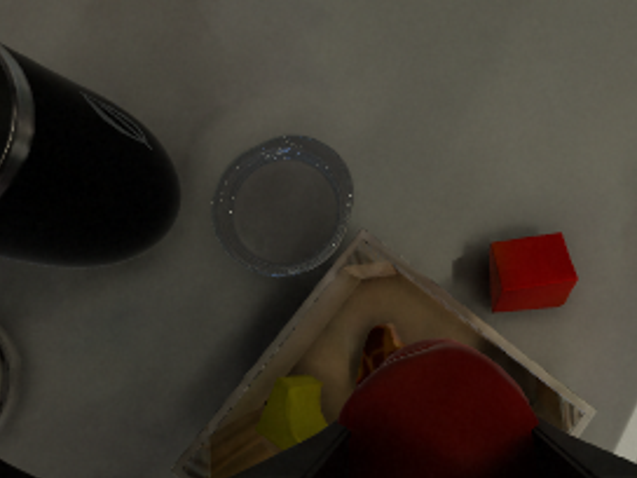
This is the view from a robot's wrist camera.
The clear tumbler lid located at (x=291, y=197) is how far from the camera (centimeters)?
~26.4 centimeters

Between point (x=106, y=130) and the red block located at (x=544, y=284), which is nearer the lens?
the red block located at (x=544, y=284)

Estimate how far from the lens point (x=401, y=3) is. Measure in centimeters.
~27.6 centimeters

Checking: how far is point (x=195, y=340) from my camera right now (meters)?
~0.273 meters

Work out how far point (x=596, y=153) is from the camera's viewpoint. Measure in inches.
~8.9 inches

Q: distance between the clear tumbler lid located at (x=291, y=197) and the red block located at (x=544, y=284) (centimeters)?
~15.4 centimeters

